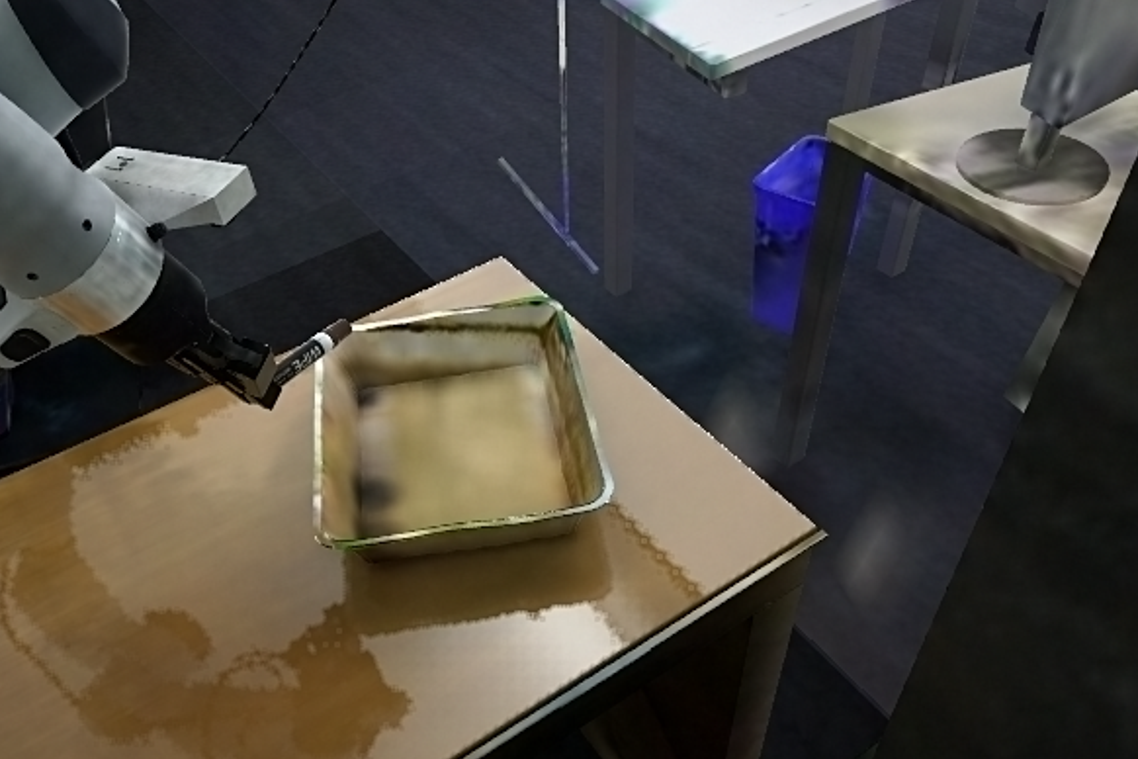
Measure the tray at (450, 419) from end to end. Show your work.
Real span ~ 25.7 cm
Endpoints: (315, 453), (592, 408)
Span in the image = sqrt((592 - 315)**2 + (453 - 408)**2) = 281 px
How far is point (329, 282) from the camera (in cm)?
251.4
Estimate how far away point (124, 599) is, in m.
0.844
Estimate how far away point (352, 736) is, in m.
0.733
